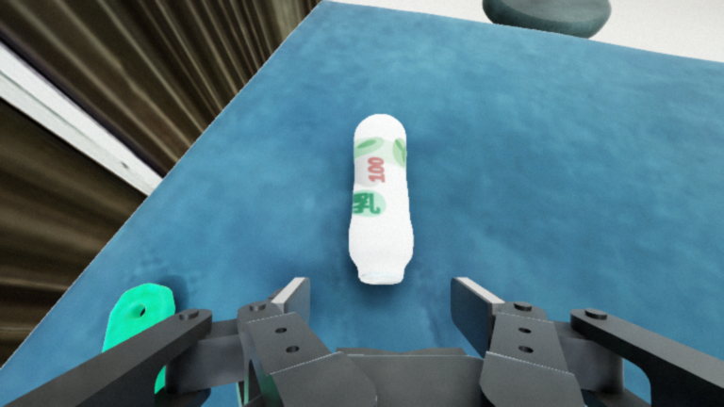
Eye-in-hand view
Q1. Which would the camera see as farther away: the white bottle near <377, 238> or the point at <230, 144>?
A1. The point at <230, 144>

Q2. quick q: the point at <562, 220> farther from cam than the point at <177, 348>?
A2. Yep

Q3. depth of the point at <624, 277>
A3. 6.1 inches

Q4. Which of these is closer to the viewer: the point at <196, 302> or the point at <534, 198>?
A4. The point at <196, 302>

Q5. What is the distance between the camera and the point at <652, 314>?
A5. 5.7 inches

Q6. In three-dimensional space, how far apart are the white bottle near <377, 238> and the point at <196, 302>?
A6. 4.4 inches

